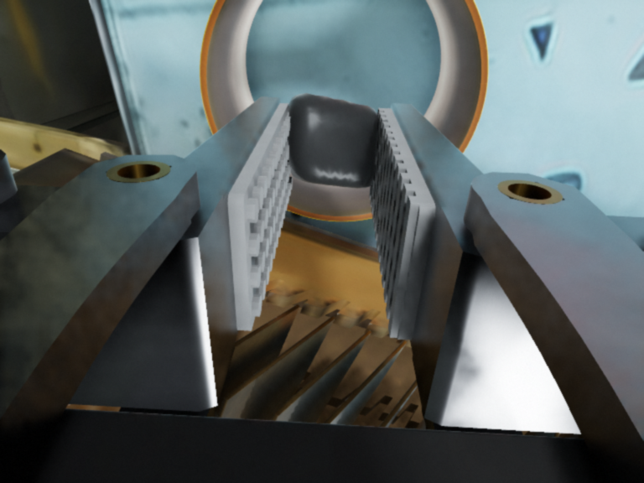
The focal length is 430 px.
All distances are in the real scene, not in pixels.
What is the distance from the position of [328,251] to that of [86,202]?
0.567 feet

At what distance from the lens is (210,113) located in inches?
5.42

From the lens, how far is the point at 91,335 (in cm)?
2.6

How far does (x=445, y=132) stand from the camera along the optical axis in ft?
0.51

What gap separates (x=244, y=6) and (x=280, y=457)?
0.16 meters

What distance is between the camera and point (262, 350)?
15.5 cm

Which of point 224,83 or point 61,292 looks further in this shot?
point 224,83

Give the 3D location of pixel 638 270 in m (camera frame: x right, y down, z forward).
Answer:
(0.022, 0.002, 0.031)

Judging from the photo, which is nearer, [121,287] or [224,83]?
[121,287]

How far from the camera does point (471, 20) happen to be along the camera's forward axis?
4.82 inches

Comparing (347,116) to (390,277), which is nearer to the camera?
(390,277)

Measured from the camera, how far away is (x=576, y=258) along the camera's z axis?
0.03 metres

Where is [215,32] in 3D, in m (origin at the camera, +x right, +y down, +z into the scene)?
(-0.032, -0.062, 0.128)

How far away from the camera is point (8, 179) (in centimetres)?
4.6

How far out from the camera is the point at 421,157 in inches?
2.57

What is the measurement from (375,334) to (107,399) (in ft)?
0.43

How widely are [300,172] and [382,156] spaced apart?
0.067ft
